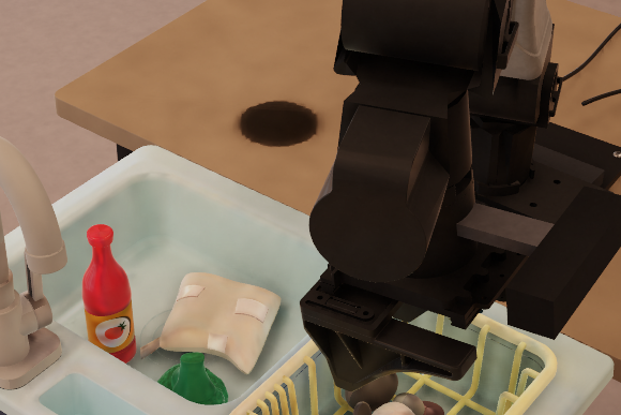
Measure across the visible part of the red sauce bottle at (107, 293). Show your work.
Actual size ≈ 3.3 cm
Opposite edges: (82, 296), (131, 291)
Size in pixels = sqrt((131 - 82)^2 + (296 - 291)^2) = 49 px
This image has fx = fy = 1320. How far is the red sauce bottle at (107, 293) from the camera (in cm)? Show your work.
Distance from the camera = focal length * actual size / size in pixels = 1320 * 3.3 / 49 = 88.9 cm
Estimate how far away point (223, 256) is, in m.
0.974
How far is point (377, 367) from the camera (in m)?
0.758
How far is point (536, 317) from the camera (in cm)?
64.5
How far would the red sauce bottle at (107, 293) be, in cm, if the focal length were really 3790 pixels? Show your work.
Distance from the camera = focal length * actual size / size in pixels = 3790 * 3.3 / 49 = 255.2 cm
